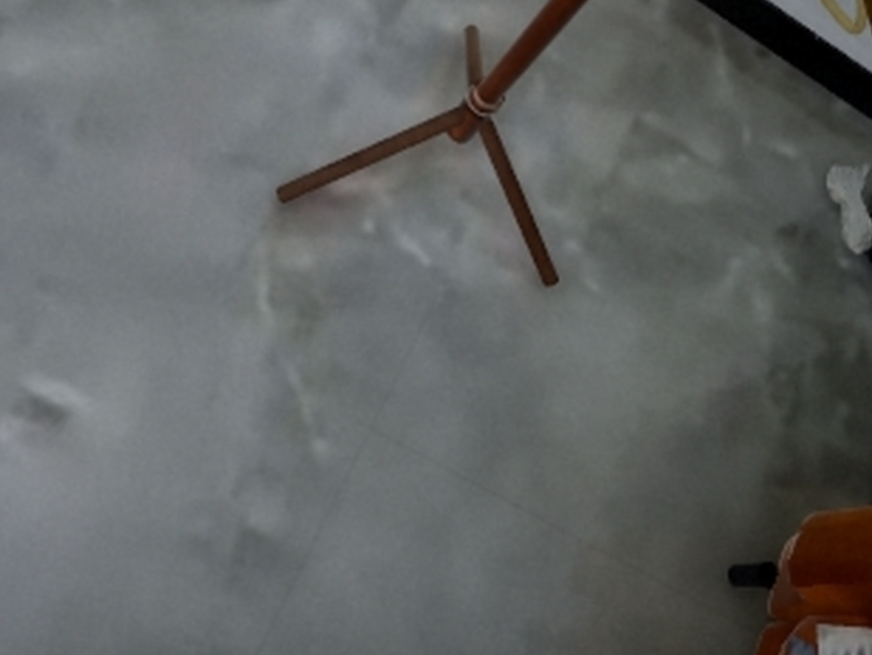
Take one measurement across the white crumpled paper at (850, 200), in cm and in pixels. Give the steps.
Real size ~ 15.0 cm
Endpoints: (849, 167), (852, 254)
Apparent size = sqrt((852 - 849)**2 + (254 - 167)**2) = 87 px
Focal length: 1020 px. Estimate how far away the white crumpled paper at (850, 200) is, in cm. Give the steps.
Distance from the camera = focal length * real size / apparent size = 1020 * 15.0 / 87 = 175.9 cm
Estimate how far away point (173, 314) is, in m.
1.244
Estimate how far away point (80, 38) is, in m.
1.301
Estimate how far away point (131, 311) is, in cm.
122.6
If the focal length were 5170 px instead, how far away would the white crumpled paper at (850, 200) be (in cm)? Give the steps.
Distance from the camera = focal length * real size / apparent size = 5170 * 15.0 / 87 = 891.4 cm
